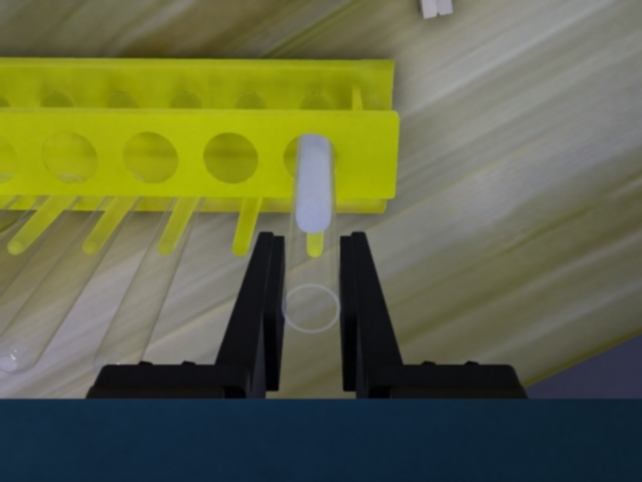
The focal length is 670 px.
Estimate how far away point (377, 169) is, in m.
0.27
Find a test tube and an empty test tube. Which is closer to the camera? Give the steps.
Test tube: at (303, 274), depth ≈ 16.9 cm
Empty test tube: at (24, 327), depth ≈ 22.2 cm
Compare the depths: 16.9 < 22.2
Closer: test tube
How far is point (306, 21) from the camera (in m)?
0.33
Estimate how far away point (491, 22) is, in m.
0.33
